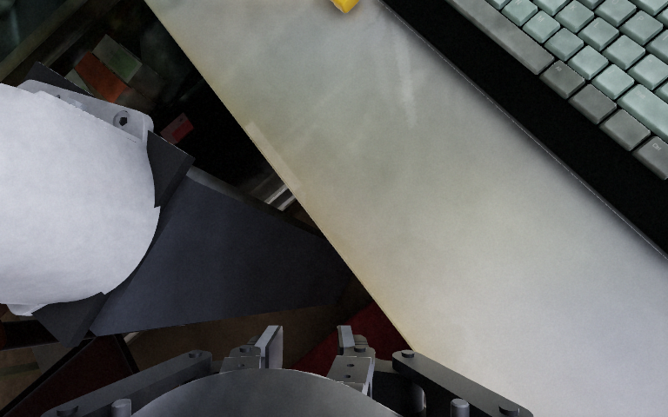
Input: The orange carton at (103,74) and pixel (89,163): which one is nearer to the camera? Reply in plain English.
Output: Of the two, the orange carton at (103,74) and pixel (89,163), the one nearest the camera is pixel (89,163).
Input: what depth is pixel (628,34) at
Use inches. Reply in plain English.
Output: In camera coordinates, pixel (628,34) has a depth of 8.8 in.
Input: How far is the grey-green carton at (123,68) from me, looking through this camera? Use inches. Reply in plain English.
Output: The grey-green carton at (123,68) sits 25.2 in from the camera.
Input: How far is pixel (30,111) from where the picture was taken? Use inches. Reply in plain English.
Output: Measured from the camera, pixel (30,111) is 9.0 in away.
